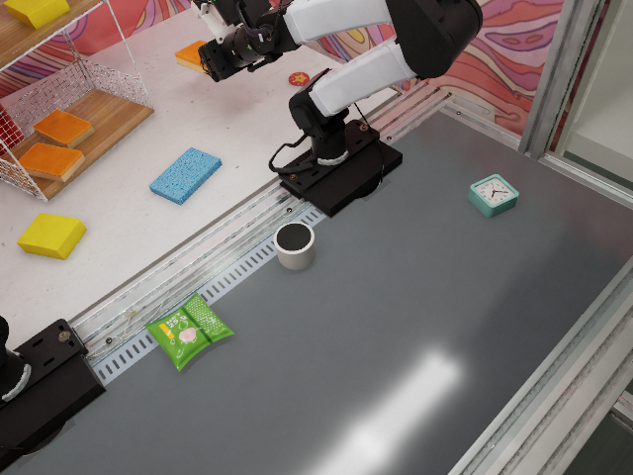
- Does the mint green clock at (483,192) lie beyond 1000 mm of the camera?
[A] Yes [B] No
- B
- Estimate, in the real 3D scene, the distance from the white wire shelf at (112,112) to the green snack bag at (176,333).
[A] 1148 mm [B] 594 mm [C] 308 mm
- B
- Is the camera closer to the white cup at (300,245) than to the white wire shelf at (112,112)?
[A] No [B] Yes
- B
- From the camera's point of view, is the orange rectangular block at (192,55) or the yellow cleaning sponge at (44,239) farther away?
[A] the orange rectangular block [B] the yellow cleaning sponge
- A
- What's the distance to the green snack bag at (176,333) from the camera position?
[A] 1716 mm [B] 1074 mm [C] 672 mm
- C
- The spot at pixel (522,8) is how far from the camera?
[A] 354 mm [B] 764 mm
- B
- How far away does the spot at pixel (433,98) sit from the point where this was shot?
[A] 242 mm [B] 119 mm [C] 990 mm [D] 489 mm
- C
